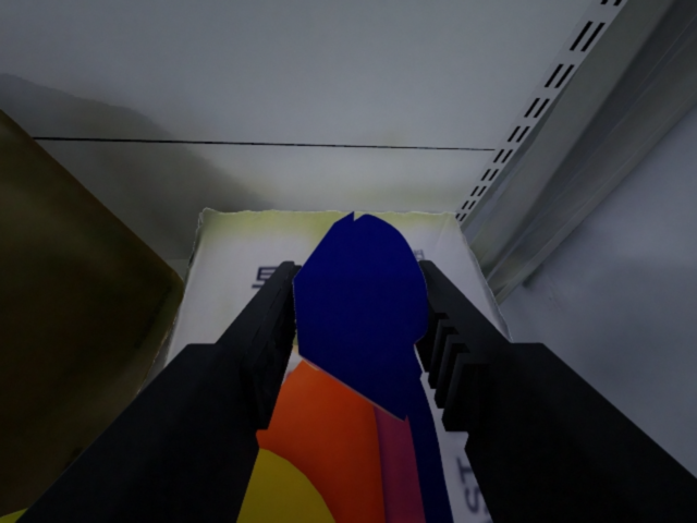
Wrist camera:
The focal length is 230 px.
Q1. In three-dimensional space, how far apart are pixel column 23, row 469 and pixel column 432, row 377? No need to be exact.
A1. 12 in

Q2. What distance is there between pixel column 361, row 279 and pixel column 27, row 236? No need to be exact.
A2. 10 in

Q3. What's the as-the-crow-flies distance from pixel column 288, row 424 to pixel column 451, row 494? No need to be exact.
A3. 5 in

Q4. whats closer to the camera pixel column 451, row 494 or pixel column 398, row 344
A4. pixel column 398, row 344

Q5. Find which of pixel column 361, row 279 and pixel column 27, row 236 lies farther from the camera.
A5. pixel column 27, row 236

Q6. If I'm looking through this camera, how far away is pixel column 23, row 469? No need to be exact.
A6. 7 in

Q7. Can you tell if pixel column 432, row 377 is closer to the camera than pixel column 288, row 424?
A7. yes

